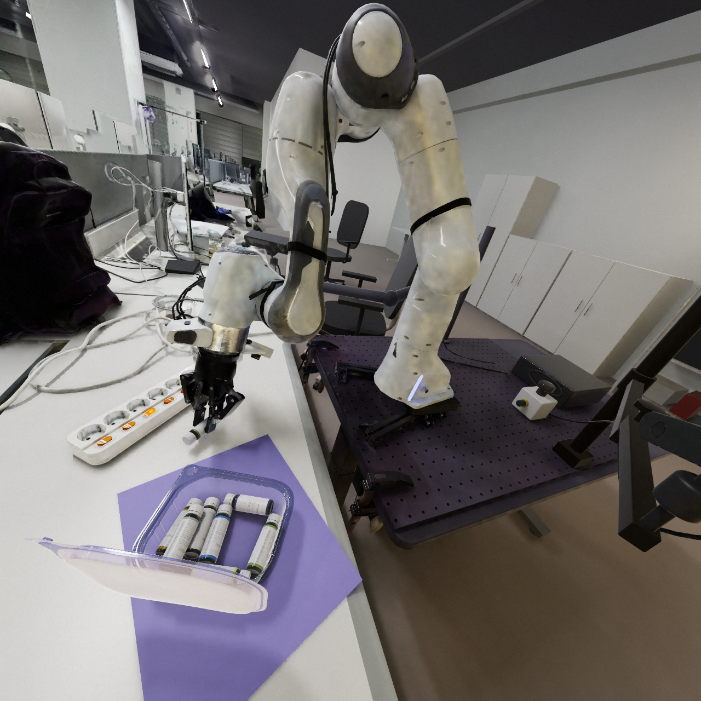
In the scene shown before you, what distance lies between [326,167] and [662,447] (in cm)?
52.1

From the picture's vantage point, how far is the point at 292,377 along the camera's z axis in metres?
0.809

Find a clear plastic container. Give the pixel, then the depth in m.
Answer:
[185, 577], 0.224 m

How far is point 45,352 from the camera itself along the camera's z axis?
69.2cm

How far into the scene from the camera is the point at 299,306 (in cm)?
44.8

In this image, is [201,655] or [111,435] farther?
[111,435]

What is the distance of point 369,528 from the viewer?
63.3 cm

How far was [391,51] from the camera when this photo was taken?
1.192 feet

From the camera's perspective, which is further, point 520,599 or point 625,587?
point 625,587

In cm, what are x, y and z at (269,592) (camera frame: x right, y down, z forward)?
(-11.3, 33.6, 38.2)

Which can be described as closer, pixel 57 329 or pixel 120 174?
pixel 57 329

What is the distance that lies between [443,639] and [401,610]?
152mm

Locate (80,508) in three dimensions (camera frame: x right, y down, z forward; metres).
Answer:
(-0.414, 0.243, 0.422)

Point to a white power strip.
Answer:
(95, 444)

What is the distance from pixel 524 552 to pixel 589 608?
249 mm

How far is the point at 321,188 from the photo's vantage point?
43.7 centimetres

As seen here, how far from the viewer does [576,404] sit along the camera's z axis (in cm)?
95.2

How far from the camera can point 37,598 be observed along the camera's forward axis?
33.4cm

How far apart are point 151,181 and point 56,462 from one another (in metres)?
1.397
